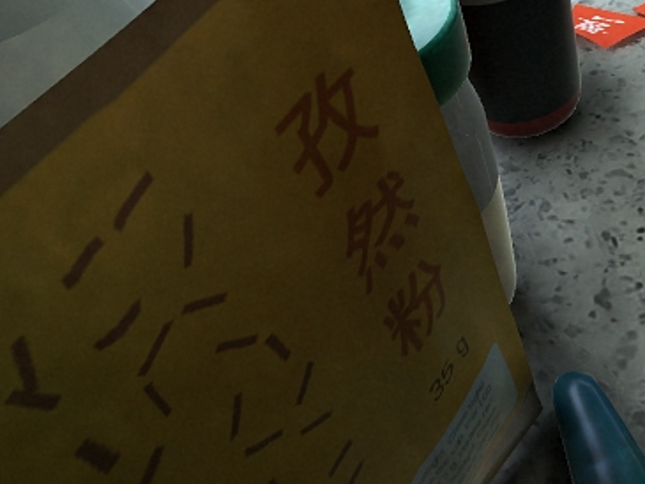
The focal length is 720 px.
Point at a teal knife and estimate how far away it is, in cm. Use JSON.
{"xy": [596, 461], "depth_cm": 17.9}
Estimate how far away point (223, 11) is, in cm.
9.4
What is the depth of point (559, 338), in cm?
21.9
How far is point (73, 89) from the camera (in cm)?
8.0
